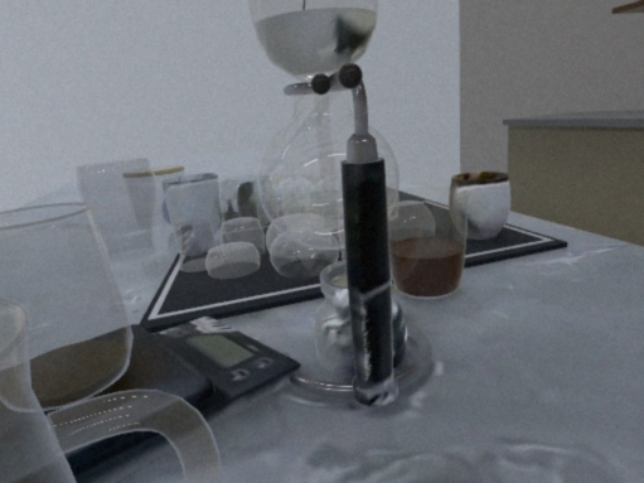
Give me the depth of the glass at pixel (224, 265). Roughly 487 mm.
Would you say the surface at (386, 397) or the clear cup at pixel (197, 250) is farther from the camera? The clear cup at pixel (197, 250) sits farther back.
distance from camera to the surface at (376, 212)? It's about 236 mm away.
From the camera, how far is the surface at (359, 209)? That's 235 mm.
